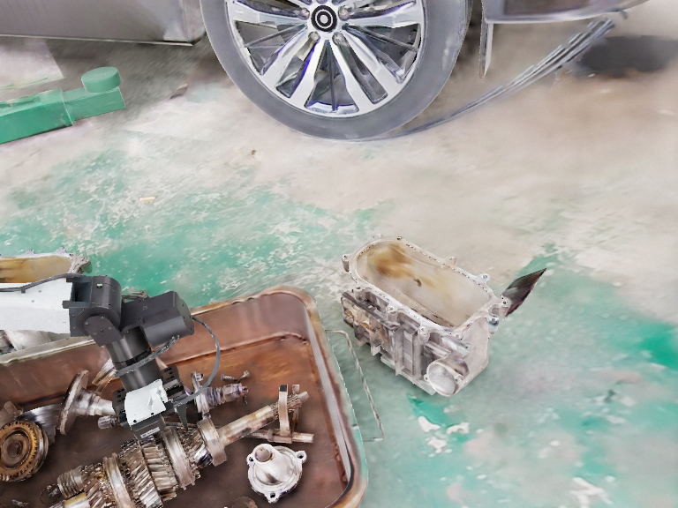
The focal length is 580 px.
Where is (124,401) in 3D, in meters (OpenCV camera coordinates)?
(-0.305, 0.210, 0.821)

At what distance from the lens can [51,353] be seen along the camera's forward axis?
0.97 metres

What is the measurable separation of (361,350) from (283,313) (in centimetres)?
15.5

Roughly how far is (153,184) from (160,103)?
510 millimetres

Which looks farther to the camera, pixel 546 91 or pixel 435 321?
pixel 546 91

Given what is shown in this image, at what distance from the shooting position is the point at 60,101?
5.471ft

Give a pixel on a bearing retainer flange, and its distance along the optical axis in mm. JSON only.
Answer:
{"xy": [282, 466], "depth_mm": 837}

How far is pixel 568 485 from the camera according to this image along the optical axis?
32.10 inches

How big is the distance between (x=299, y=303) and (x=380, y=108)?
70.4 centimetres

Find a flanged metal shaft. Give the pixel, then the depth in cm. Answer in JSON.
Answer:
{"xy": [79, 399], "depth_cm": 92.6}

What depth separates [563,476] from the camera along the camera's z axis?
826 millimetres

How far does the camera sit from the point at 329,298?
1144mm

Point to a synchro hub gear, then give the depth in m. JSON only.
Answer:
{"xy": [33, 459], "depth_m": 0.885}

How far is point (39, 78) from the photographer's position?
2.14 metres

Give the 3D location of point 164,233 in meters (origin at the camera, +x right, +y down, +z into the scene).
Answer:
(-0.411, -0.049, 1.360)

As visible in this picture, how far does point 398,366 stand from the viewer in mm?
962

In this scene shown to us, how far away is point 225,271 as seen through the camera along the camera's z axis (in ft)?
4.05

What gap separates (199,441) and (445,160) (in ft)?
3.15

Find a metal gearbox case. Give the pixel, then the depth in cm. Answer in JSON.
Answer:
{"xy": [407, 325], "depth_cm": 91.3}

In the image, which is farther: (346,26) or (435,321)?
(346,26)

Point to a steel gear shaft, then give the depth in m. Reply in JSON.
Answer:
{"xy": [149, 482], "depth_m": 0.782}
